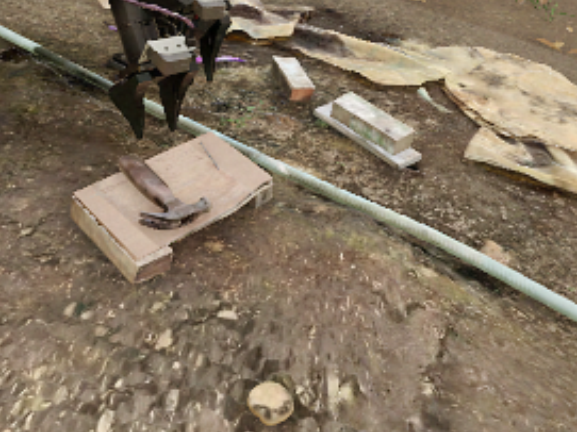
Q: please estimate depth for the pale wooden block @ <352, 115>
A: 1.46 metres
Q: Which is the closer of the two, the spot at <360, 226> or the long pale wooden board @ <401, 162>?
A: the spot at <360, 226>
Q: Calculate the distance from the long pale wooden board @ <401, 162> to the pale wooden block @ <352, 115>.
A: 0.15 metres
Q: please estimate depth for the spot at <388, 62>
A: 1.86 metres
Q: depth check: the spot at <245, 160> beyond the spot at <473, 88>?
A: no
Q: From the camera's point of view, is the spot at <371, 62> or the spot at <356, 381> farther away?
A: the spot at <371, 62>
